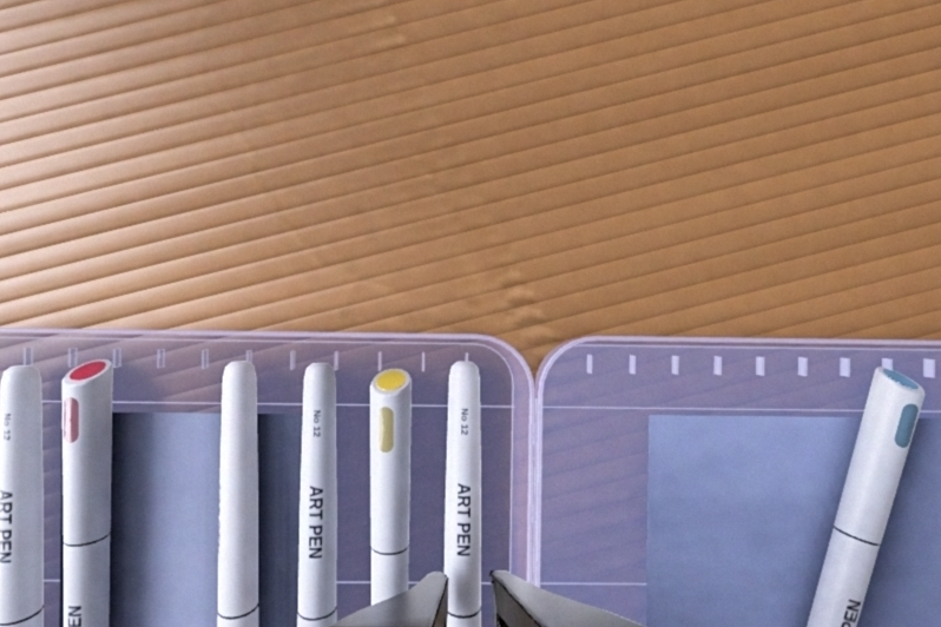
Is the spot at (767,78) less than 27cm from the gripper's fingertips? Return a boolean.
Answer:
true
lateral offset of the spot at (737,279) from the gripper fingers?
Answer:
right 9.2cm
What distance is the spot at (737,279) from the camera at?
Answer:
~16.8cm
in my own camera frame should I move up or down so I'm pointing straight at the spot at (737,279)
Answer:
up
